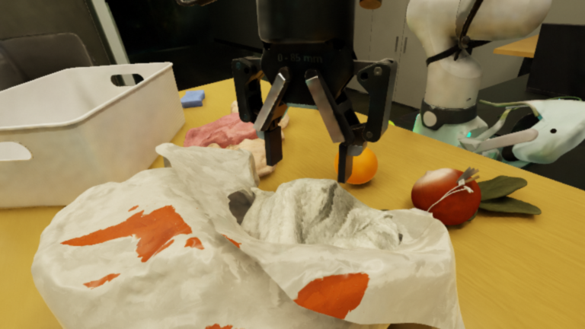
Input: Which of the dark red toy at (440, 196) or the blue sponge at (199, 97) is the shorter distance from the camera?
Output: the dark red toy
Input: If you stretched a string from the dark red toy at (440, 196) straight to the blue sponge at (199, 97), how long would it be (millimetres)?
Output: 771 mm
Input: Checking: how far is the spot at (442, 247) from my camera right now (millimetres)?
Output: 235 mm
Input: So how far is the spot at (255, 328) from the spot at (141, 212) (millimetres)?
Output: 160 mm
